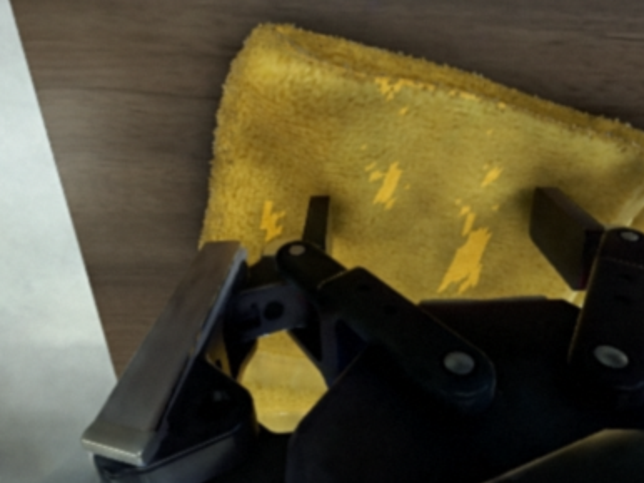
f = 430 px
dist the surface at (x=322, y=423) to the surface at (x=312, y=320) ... 5.1 cm
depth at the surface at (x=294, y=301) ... 11.8 cm
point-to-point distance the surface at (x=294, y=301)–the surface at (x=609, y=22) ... 14.5 cm
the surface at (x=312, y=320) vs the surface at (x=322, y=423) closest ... the surface at (x=322, y=423)
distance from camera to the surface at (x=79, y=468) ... 142.5 cm
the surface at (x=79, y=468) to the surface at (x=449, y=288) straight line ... 159.5 cm
